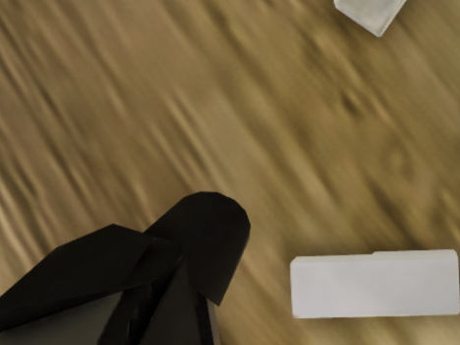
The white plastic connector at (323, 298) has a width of 1.1 centimeters.
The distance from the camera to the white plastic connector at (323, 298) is 13.6 centimeters.
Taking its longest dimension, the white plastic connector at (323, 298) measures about 2.6 centimeters.
